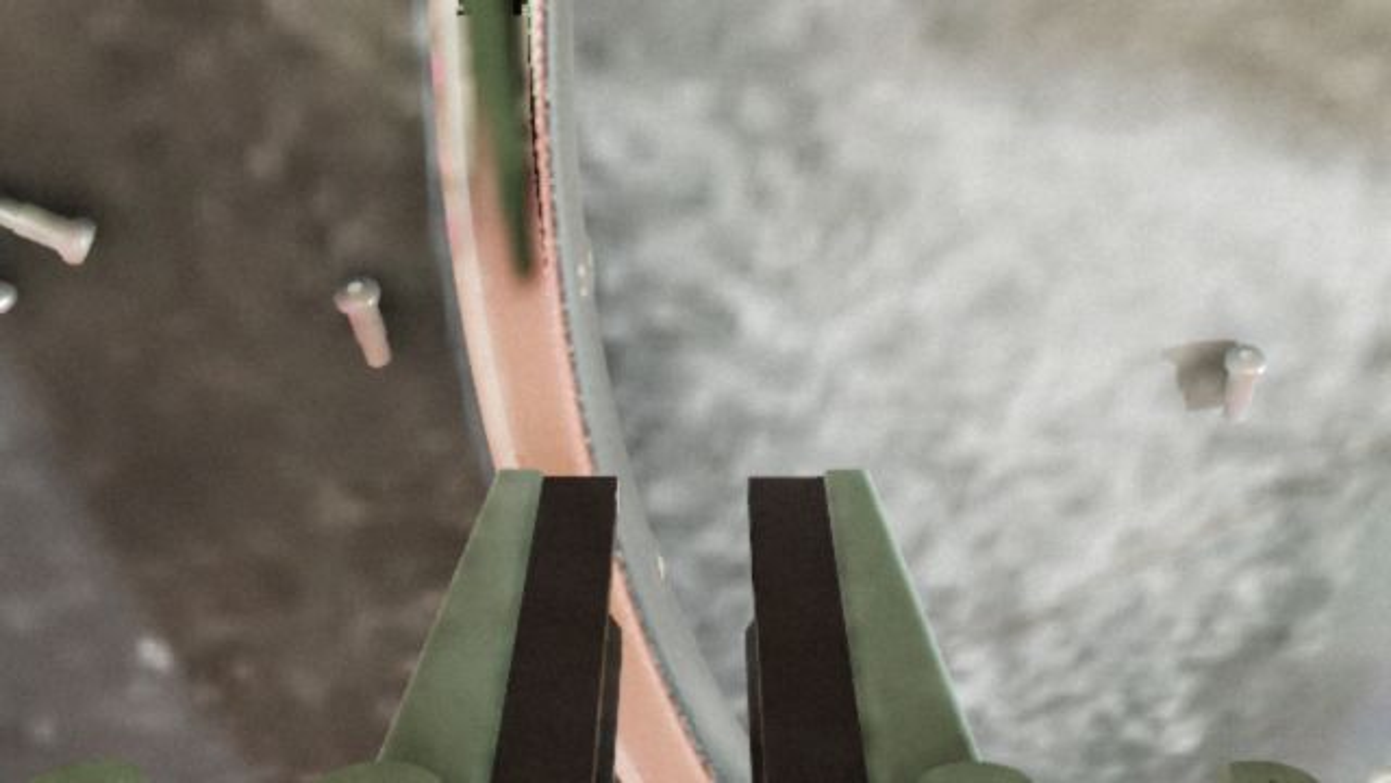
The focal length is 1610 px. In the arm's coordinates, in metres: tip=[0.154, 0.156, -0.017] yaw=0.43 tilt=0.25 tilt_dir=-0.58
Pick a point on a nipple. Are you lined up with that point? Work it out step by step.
Nipple: pixel (33, 222)
Spot straight below the gripper: (614, 199)
Gap right in the picture ~ -0.074 m
Gap up in the picture ~ 0.006 m
Picture right, in the arm's axes = (cos(yaw), sin(yaw)) = (cos(0.43), sin(0.43)) = (0.909, 0.417)
Picture up, in the arm's axes = (-sin(yaw), cos(yaw)) = (-0.417, 0.909)
Move = gap right * picture right + gap up * picture up = -0.074 * (0.909, 0.417) + 0.006 * (-0.417, 0.909) = (-0.070, -0.025) m
Target = tip + move = (0.154, 0.156) + (-0.070, -0.025) = (0.084, 0.131) m
Distance to move = sqrt((-0.070)**2 + (-0.025)**2) = 0.074 m
Lined up (within 0.02 m)? 0.074 >= 0.02, so no
